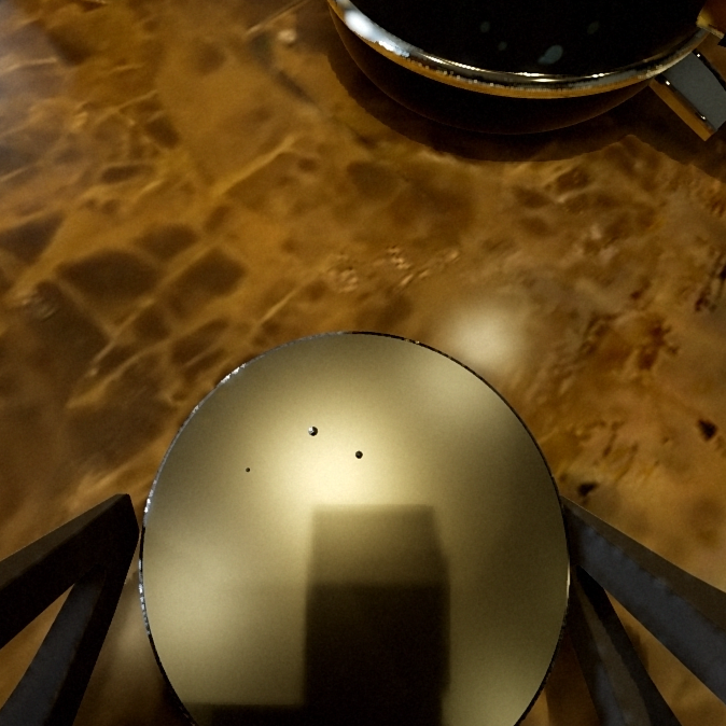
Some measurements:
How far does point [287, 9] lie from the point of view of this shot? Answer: about 19.4 centimetres
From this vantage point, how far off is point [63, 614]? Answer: about 8.7 centimetres
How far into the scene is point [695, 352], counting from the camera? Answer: about 14.9 centimetres
